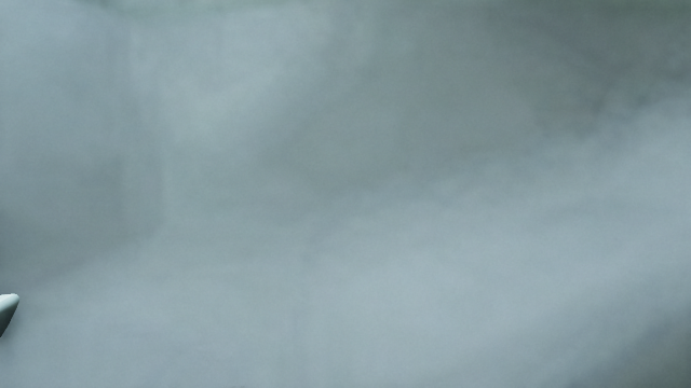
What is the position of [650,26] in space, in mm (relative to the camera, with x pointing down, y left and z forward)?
(-20, -36, 72)

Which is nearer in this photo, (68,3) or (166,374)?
(166,374)

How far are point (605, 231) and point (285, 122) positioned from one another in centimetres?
3.5

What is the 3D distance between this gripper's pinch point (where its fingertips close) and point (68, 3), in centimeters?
5.6

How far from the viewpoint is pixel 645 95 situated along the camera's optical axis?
72mm

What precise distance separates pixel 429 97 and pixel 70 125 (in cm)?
3.9

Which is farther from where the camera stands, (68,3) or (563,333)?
(68,3)

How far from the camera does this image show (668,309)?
0.054 meters

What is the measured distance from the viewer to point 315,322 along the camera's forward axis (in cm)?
5.7

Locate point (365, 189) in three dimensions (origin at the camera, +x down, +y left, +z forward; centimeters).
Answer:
(-0.1, -0.2, 6.5)

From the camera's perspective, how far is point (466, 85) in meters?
0.069

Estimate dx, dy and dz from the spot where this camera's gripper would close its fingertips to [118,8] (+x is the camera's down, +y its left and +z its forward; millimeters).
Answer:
(-36, 36, 3)

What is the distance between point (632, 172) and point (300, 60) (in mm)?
39

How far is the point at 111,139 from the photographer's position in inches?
2.57

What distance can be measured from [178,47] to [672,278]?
59mm

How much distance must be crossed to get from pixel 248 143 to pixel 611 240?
3.8 cm

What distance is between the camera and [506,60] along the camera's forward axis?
71 millimetres

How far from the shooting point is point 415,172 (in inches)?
2.60

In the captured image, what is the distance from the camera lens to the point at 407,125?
6.7 centimetres

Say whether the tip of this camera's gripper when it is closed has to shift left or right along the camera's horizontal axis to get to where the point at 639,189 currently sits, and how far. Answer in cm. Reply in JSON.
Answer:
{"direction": "right", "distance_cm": 2.3}

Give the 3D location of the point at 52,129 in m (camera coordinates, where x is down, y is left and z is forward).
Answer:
(-0.007, 0.031, 0.064)

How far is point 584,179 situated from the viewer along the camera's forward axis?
6.6 cm

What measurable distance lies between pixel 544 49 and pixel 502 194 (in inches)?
0.76
